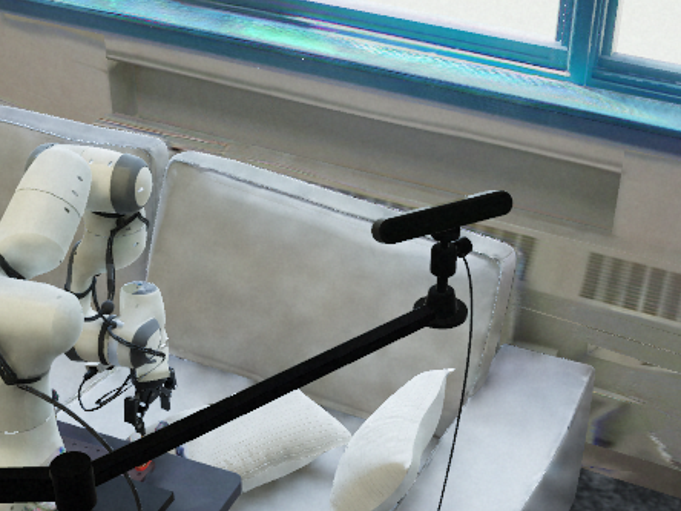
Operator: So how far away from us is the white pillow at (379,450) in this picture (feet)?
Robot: Roughly 7.4 ft.
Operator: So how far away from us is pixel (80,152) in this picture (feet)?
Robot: Roughly 6.5 ft.
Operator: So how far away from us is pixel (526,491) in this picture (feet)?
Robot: Roughly 7.7 ft.
